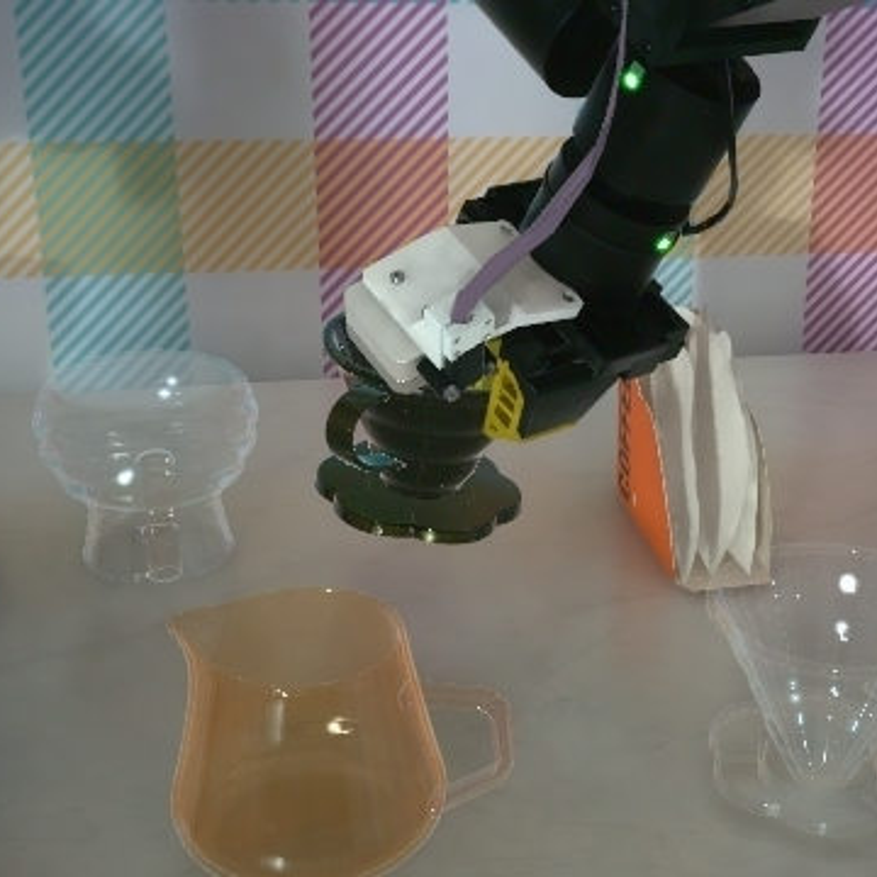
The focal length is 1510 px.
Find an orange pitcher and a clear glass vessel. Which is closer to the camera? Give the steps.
Orange pitcher: at (317, 766), depth ≈ 53.2 cm
Clear glass vessel: at (135, 449), depth ≈ 72.2 cm
Depths: 53.2 < 72.2
Answer: orange pitcher
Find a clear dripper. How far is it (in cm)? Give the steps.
Position in the image: (870, 610)
Endpoints: (793, 825), (853, 546)
Span in the image = sqrt((853 - 793)^2 + (825 - 546)^2) = 285 px
Physical span ≈ 12.4 cm
Distance from the camera = focal length * physical span / span in the image = 1510 * 12.4 / 285 = 65.7 cm
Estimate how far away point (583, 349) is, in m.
0.591
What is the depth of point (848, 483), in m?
0.918
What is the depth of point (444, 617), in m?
0.749
